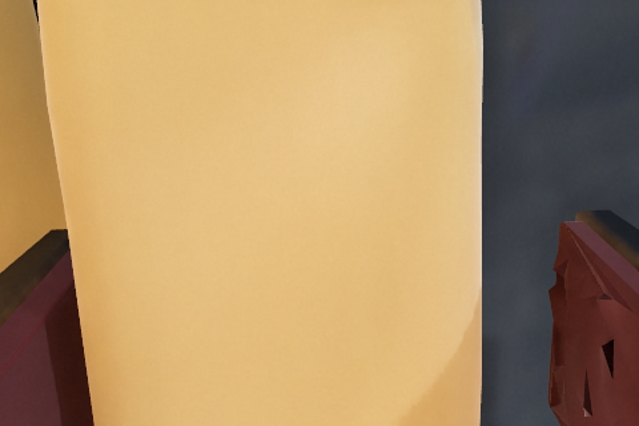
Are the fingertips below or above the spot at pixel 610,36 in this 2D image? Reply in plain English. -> In the 2D image, the fingertips are below the spot at pixel 610,36.
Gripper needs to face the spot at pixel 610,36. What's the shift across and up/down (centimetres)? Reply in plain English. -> Move 3.8 cm to the right and 2.8 cm up to align with the spot at pixel 610,36.
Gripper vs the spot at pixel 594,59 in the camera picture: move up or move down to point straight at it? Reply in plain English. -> Up, in the camera frame.
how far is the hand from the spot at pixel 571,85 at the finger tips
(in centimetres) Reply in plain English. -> Around 4.9 cm, I'd say.
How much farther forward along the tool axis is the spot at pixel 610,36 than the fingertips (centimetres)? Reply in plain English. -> 3.0 cm more.
